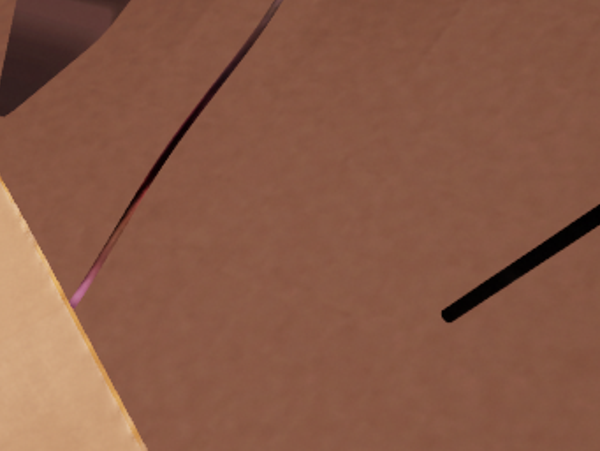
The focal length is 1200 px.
- camera to pixel x=69, y=420 distance pls
- Estimated at 385 mm.
- what depth is pixel x=48, y=280 at
- It's roughly 428 mm from the lens.
- Give the 3D distance separating pixel x=69, y=420 and pixel x=69, y=443.
- I get 9 mm.
- how far is it pixel x=579, y=222 to pixel x=80, y=340
- Around 983 mm.
- Give me the direct distance from pixel x=48, y=280 to pixel x=122, y=430.
- Close to 76 mm.
